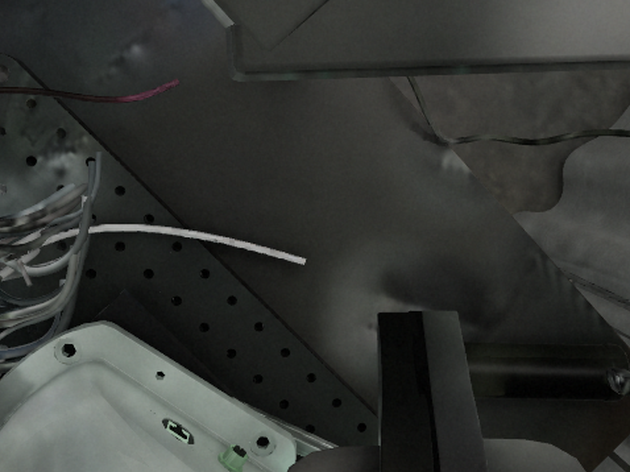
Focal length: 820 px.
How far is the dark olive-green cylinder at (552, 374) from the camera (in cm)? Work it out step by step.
Real size ≈ 3.8 cm
Edges: (552, 399), (553, 344)
Apparent size = √((553 − 552)² + (399 − 344)²) = 55 px
Depth = focal length × real size ÷ apparent size = 820 × 3.8 ÷ 55 = 56.7 cm
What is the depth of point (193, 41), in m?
0.542
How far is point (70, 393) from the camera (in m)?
0.462
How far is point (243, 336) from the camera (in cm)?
55.0
